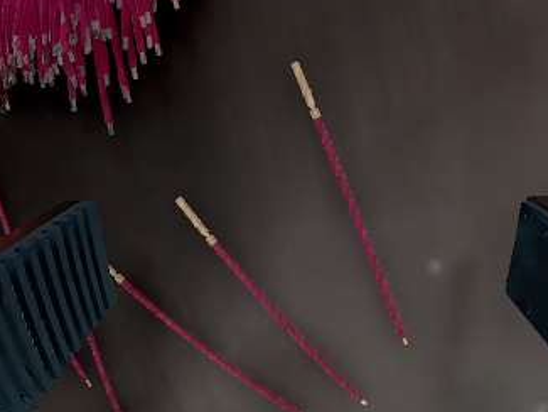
If you stretched a string from the magenta wire @ (295, 68) straight to pixel (177, 308), how long would it be, in m? A rough figure will do. Leave out the unit.
0.08
How much is the distance from pixel (356, 122) to pixel (267, 355), in m? A rough figure will do. Leave out the unit.
0.08
What's the distance to the magenta wire @ (295, 68) from the camera position, in m? A rough figure will do. Leave out the unit.
0.10
How far away from the viewer does pixel (177, 308) sit, in m? A rough figure will do. Leave out the unit.
0.11
